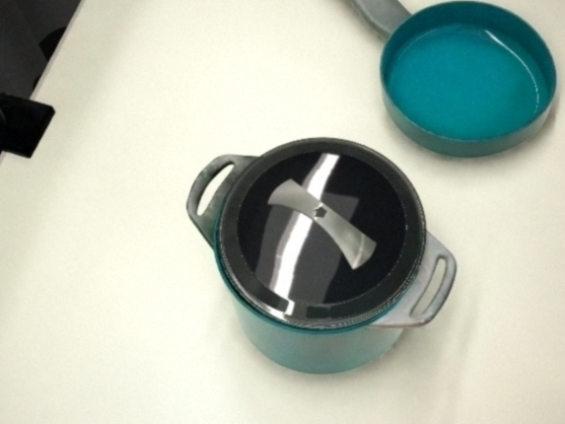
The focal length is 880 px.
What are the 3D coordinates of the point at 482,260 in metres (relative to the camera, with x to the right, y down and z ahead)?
(0.125, 0.030, 0.548)

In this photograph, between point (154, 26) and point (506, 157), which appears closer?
point (506, 157)

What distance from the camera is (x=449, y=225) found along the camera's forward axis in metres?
0.56

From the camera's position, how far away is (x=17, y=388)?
0.53 metres

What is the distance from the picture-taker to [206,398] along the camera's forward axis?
1.698 ft

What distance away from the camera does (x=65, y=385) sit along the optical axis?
1.726ft

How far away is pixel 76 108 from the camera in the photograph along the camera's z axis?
2.026ft

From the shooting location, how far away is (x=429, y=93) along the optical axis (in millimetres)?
604

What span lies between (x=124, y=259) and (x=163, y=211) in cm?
4.1

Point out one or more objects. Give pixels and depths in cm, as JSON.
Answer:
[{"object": "blue frying pan", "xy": [451, 81], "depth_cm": 60.8}, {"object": "pot lid", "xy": [288, 233], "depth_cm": 46.2}]

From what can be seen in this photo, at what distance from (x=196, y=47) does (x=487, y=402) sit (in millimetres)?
318

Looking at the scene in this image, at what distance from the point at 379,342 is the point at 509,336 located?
0.09 metres

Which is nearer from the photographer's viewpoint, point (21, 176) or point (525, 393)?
point (525, 393)

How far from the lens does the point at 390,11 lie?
619 millimetres

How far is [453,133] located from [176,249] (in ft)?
0.65

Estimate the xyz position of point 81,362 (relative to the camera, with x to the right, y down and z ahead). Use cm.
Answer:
(-12.1, 9.1, 53.2)

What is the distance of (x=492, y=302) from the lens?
535 mm

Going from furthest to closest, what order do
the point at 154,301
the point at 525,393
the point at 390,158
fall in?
the point at 390,158
the point at 154,301
the point at 525,393
